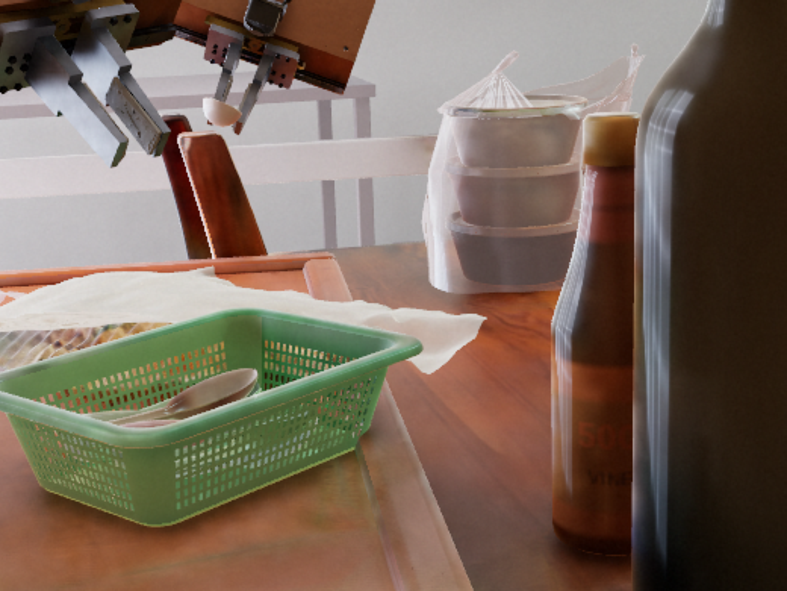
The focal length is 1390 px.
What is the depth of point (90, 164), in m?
2.56
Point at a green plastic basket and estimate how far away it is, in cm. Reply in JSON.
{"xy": [144, 462], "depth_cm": 62.1}
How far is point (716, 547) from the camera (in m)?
0.59
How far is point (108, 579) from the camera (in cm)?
59.1
